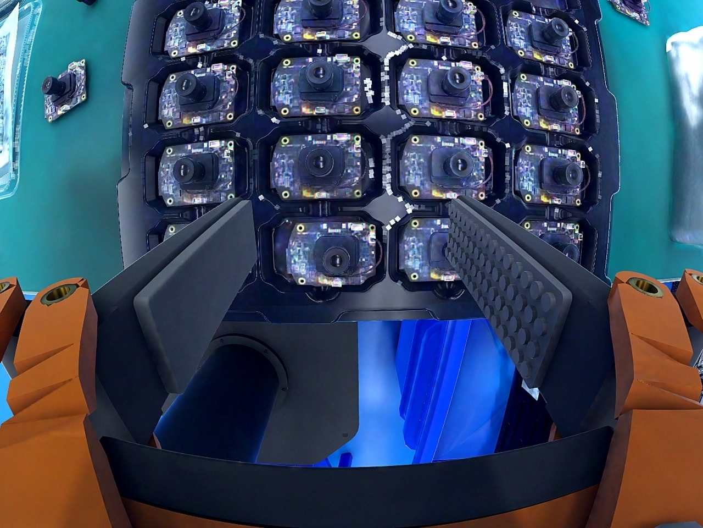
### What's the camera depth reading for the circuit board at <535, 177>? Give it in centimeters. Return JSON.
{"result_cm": 19.4}

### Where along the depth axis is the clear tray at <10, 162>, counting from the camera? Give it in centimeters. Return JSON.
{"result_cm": 17.9}

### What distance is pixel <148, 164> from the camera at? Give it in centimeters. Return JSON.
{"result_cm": 18.3}

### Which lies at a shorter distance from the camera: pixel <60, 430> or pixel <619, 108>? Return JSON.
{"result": "pixel <60, 430>"}

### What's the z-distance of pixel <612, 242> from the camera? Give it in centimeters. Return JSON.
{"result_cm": 21.3}

